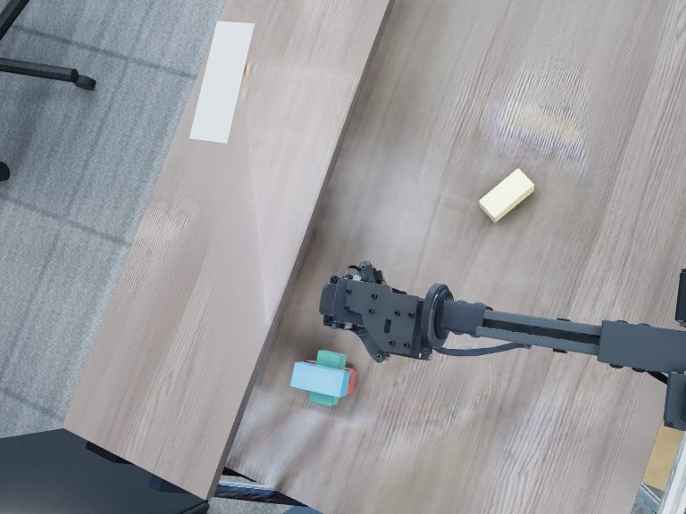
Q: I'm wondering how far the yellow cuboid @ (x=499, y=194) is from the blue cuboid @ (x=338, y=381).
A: ~0.290 m
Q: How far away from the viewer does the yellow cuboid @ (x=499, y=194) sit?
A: ~0.750 m
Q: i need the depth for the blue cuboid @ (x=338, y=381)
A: ~0.705 m
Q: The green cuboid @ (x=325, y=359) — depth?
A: ~0.741 m
